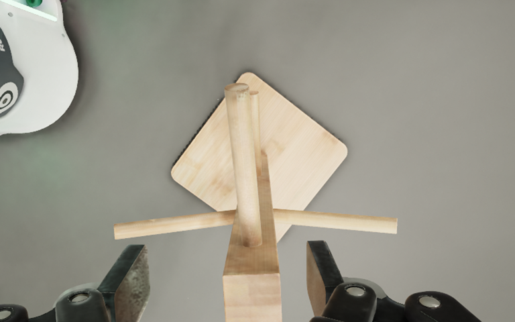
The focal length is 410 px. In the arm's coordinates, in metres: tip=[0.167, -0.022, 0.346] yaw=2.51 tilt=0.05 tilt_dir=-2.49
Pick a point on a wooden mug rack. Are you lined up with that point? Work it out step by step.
Wooden mug rack: pixel (267, 155)
Where the gripper would land: (242, 153)
Error right in the picture ≈ 0.030 m
Error up in the picture ≈ -0.004 m
Picture right, in the arm's axes = (cos(yaw), sin(yaw)) = (cos(2.51), sin(2.51)) = (-0.807, 0.590)
Picture up, in the arm's axes = (-sin(yaw), cos(yaw)) = (-0.590, -0.807)
Move = error right × picture right + error up × picture up = 0.030 × (-0.807, 0.590) + (-0.004) × (-0.590, -0.807) = (-0.022, 0.021) m
Goal = tip + move = (0.167, -0.022) + (-0.022, 0.021) = (0.145, -0.001) m
Distance to move = √((-0.022)² + 0.021²) = 0.030 m
Lined up (within 0.02 m)? 0.030 ≥ 0.02, so no
